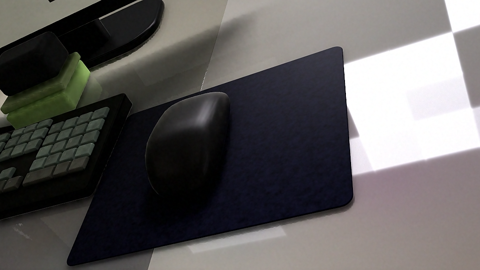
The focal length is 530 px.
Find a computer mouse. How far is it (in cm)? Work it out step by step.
Pixel: (194, 122)
Opposite edges: (149, 137), (222, 150)
Span in the image = √((222 − 149)² + (150 − 137)²) = 74 px
Physical span ≈ 5.7 cm
Distance from the camera = focal length × physical span ÷ span in the image = 530 × 5.7 ÷ 74 = 40.8 cm
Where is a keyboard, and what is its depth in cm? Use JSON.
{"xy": [71, 159], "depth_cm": 47.6}
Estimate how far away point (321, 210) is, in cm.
31.4
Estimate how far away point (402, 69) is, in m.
0.383
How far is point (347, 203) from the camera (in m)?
0.310
